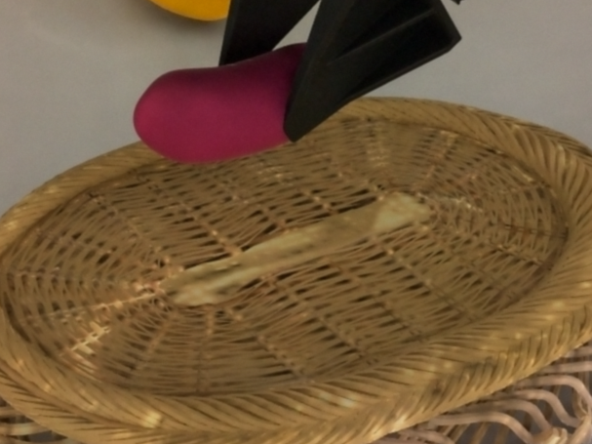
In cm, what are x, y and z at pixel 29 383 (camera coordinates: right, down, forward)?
(-9.6, 5.8, 72.0)

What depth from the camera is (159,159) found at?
859 mm

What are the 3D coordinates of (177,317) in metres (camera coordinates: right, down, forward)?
(-0.045, 0.036, 0.759)

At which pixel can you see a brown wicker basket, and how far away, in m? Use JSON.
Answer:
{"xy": [422, 265], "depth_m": 0.799}

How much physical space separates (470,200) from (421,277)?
65 millimetres

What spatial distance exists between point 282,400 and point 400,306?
0.084 m

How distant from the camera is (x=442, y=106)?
89.9 centimetres

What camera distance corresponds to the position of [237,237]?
0.810m

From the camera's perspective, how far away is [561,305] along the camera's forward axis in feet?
2.522

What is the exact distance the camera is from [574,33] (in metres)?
1.115

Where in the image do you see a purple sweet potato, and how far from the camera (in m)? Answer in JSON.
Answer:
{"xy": [173, 122], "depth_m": 0.789}

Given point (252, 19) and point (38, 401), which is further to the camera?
point (252, 19)

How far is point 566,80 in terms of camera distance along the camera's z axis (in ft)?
3.500

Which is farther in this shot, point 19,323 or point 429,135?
point 429,135

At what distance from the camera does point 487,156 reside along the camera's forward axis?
874mm

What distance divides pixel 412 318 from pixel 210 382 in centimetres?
8.9

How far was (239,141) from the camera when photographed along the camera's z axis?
79.9cm

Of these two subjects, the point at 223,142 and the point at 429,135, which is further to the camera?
the point at 429,135

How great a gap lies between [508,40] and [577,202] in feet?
0.933
